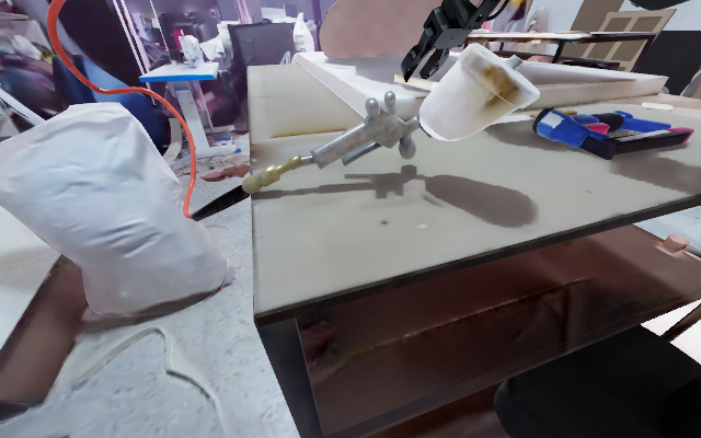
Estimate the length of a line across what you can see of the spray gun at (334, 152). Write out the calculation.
True size ≈ 37.8 cm
Opposite edges: (190, 214), (487, 88)
Size in pixels = √((487 - 190)² + (214 - 88)²) = 323 px
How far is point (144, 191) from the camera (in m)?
1.033
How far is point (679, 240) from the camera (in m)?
0.805
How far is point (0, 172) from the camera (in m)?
0.804
